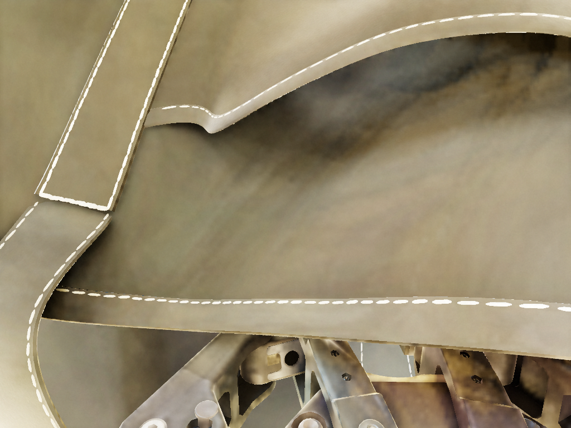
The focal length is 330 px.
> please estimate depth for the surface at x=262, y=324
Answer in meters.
roughly 0.091 meters
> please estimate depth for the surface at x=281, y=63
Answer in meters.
roughly 0.129 meters
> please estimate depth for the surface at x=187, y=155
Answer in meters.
roughly 0.137 meters
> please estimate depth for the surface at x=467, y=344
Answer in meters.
roughly 0.064 meters
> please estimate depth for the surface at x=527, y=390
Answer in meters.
roughly 0.110 meters
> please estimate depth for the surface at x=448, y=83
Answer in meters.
roughly 0.148 meters
